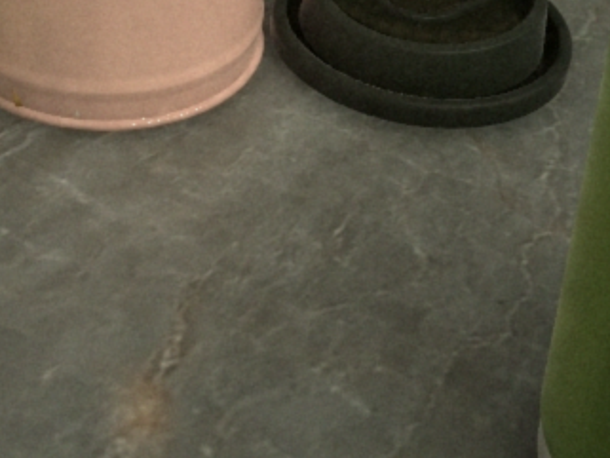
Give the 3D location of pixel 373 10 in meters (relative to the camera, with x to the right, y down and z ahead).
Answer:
(0.020, -0.063, 0.297)

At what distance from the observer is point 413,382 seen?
22.4cm

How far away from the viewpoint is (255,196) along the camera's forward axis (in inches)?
10.24

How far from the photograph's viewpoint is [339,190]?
26.5 cm

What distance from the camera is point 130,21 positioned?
0.820ft

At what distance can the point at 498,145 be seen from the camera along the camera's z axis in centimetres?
28.6

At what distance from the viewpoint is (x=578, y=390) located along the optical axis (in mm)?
180

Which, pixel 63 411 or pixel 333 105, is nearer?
pixel 63 411

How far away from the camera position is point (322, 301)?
0.779ft

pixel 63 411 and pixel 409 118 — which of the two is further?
pixel 409 118

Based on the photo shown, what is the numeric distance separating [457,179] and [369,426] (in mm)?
84

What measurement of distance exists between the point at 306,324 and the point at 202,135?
69 mm

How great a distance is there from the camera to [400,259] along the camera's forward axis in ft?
0.820

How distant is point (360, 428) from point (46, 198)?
0.315 ft

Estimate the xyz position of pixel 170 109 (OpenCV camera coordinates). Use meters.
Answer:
(-0.036, -0.032, 0.274)

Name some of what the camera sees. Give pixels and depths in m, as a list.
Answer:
- black cup lid (381,29): 0.290 m

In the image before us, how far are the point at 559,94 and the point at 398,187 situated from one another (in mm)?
69
